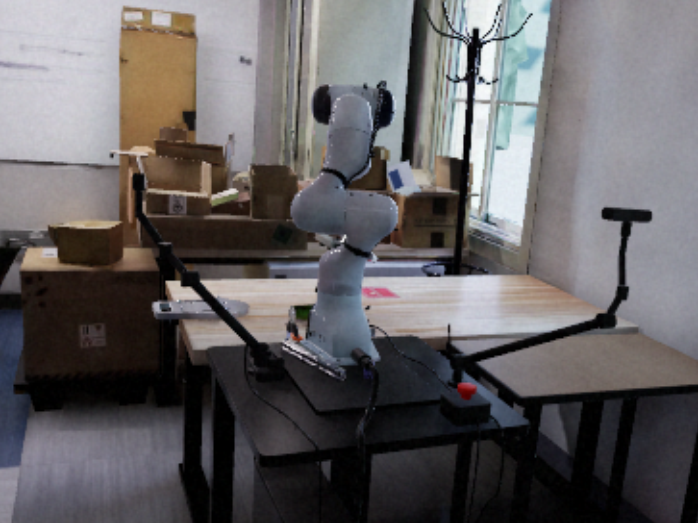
In camera coordinates, the open carton located at (177, 195) has a depth of 3.29 m.
From the camera's viewpoint, the farther of the large cardboard box located at (79, 316) and the spot at pixel (266, 423) is the large cardboard box located at (79, 316).
Checking the spot at pixel (402, 383) against the spot at pixel (500, 298), the farther from the camera turns out to be the spot at pixel (500, 298).
